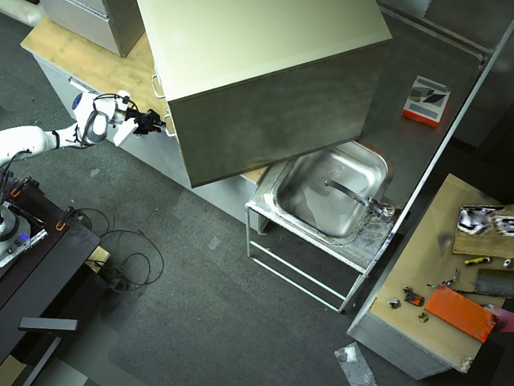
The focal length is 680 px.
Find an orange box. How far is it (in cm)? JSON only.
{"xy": [453, 306], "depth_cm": 246.6}
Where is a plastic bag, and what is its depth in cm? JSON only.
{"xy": [360, 369], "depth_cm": 329.7}
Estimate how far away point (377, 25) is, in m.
2.088
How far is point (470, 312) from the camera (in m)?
2.456
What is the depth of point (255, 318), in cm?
339.7
